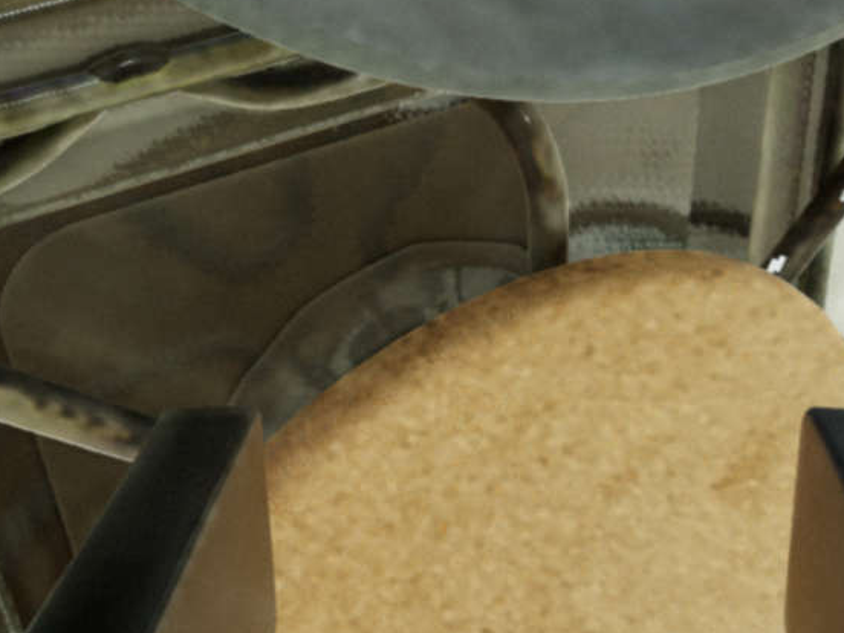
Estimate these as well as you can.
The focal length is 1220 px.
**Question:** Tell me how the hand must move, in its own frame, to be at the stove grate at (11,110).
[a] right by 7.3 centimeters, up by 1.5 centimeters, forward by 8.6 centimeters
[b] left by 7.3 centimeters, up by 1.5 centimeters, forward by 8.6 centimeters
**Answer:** b

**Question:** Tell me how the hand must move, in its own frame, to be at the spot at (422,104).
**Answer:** left by 1.9 centimeters, up by 0.2 centimeters, forward by 15.4 centimeters

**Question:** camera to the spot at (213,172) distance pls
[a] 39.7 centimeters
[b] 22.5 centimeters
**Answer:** b

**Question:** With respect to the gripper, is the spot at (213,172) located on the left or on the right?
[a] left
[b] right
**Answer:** a

